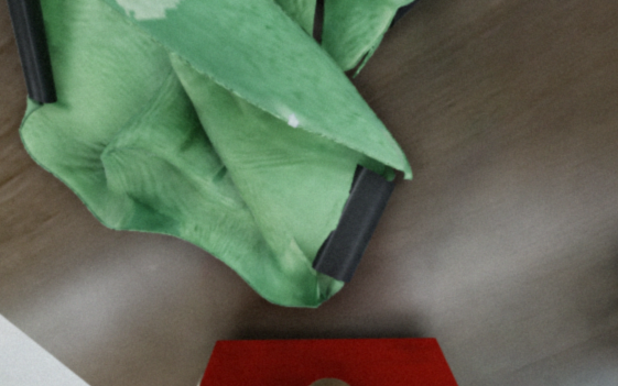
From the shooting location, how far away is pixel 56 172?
0.12 metres

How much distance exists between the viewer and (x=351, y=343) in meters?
0.15

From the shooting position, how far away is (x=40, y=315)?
161 mm

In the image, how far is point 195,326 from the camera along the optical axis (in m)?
0.16

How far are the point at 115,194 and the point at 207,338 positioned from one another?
0.324 feet

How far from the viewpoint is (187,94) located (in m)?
0.10

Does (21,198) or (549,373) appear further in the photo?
(549,373)

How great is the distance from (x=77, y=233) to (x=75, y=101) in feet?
0.21

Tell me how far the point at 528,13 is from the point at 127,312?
229 mm

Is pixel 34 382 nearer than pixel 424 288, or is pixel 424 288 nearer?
pixel 424 288

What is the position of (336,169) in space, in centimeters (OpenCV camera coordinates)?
(1.1, -1.0, 11.8)

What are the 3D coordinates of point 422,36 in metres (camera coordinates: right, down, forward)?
(0.043, -0.059, 0.108)

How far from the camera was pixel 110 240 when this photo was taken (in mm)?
143

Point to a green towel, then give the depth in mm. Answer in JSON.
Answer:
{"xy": [181, 25], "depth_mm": 66}

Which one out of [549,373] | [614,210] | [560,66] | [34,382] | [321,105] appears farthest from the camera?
[34,382]

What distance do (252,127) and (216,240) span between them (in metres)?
0.06

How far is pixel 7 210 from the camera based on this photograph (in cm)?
13.8

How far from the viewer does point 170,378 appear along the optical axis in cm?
17.8
